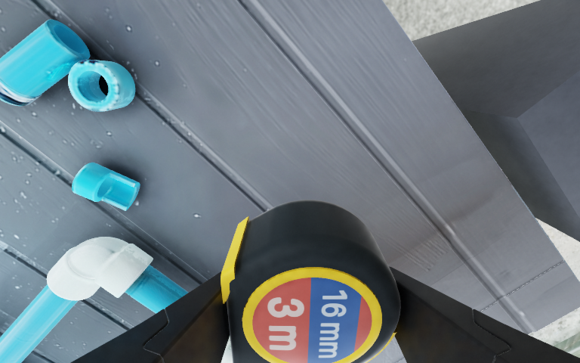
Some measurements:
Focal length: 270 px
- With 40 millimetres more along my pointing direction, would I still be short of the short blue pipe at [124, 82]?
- Yes
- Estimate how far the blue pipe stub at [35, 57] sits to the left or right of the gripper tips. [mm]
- Left by 135 millimetres
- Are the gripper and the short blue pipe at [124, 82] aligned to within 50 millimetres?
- No
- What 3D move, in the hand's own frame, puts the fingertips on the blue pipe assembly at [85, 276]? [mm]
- Left by 134 millimetres, down by 41 millimetres, forward by 47 millimetres
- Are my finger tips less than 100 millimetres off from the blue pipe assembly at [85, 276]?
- No
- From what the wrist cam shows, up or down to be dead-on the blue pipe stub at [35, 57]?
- Up
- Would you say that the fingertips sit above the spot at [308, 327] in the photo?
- Yes
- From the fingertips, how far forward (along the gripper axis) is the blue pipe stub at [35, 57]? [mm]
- 60 millimetres
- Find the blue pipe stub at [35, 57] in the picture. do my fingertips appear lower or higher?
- Lower
